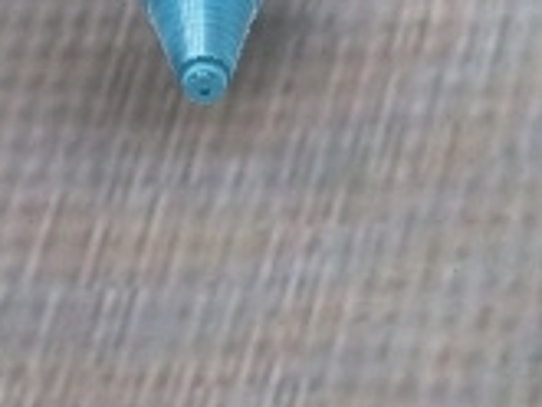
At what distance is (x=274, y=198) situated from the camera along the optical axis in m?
1.34

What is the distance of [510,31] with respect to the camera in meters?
1.37

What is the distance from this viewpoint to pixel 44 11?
4.633 feet

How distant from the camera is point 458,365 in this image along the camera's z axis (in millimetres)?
1289

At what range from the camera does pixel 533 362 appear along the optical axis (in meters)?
1.28
